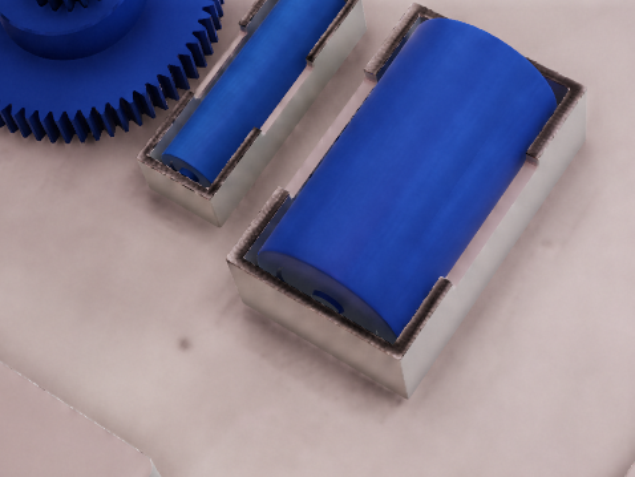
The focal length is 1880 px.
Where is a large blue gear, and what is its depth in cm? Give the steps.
Location: (172, 37)
Edge pixels: (79, 2), (79, 138)
Apparent size = 138 − 2 = 136 px
Real size ≈ 2.8 cm
Depth = focal length × real size / apparent size = 1880 × 2.8 / 136 = 38.7 cm
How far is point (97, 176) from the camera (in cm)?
39.3
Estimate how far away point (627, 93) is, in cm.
38.1
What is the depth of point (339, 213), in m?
0.344
